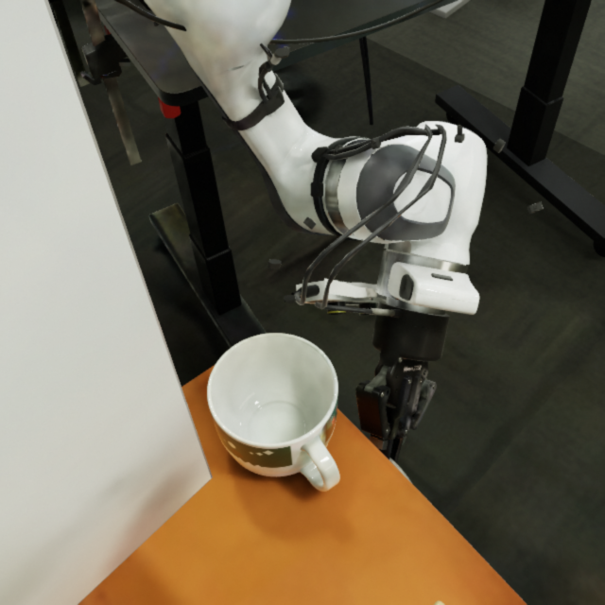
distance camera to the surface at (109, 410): 0.36 meters
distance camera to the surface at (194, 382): 0.74 meters
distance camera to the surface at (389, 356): 0.69 meters
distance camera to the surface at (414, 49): 2.08 meters
